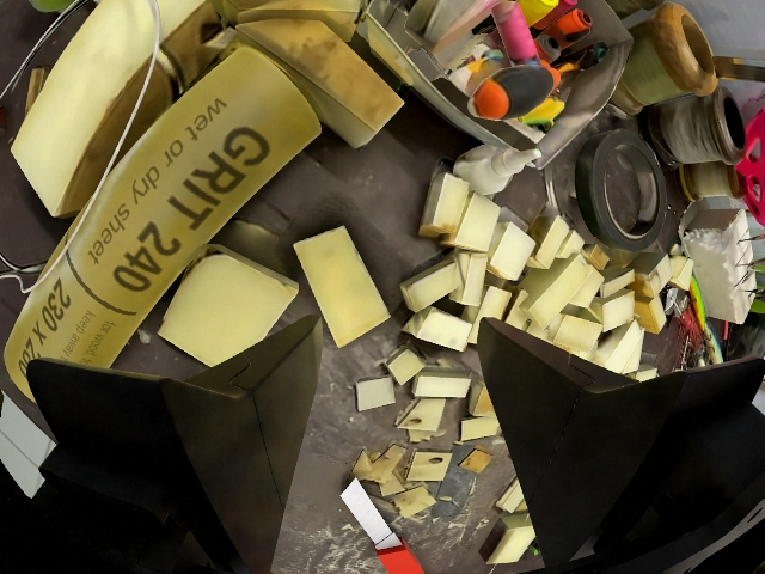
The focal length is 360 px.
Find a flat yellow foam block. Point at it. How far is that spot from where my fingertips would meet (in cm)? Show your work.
Where the fingertips would meet: at (401, 333), depth ≈ 10.8 cm
Flat yellow foam block: at (320, 256), depth ≈ 20.7 cm
Forward = object depth − fingertip depth = 20.7 − 10.8 = 9.9 cm
Right of the fingertips ≈ -4.2 cm
Down from the fingertips ≈ -3.2 cm
Total distance = √(forward² + right² + down²) = √(9.9² + (-4.2)² + (-3.2)²) = 11.2 cm
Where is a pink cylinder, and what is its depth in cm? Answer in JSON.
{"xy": [516, 25], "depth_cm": 18.3}
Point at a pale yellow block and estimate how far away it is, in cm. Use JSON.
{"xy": [562, 272], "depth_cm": 22.7}
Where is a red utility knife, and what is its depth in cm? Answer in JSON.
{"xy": [361, 508], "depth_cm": 24.1}
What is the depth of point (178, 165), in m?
0.140
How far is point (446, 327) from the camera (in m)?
0.226
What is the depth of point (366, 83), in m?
0.170
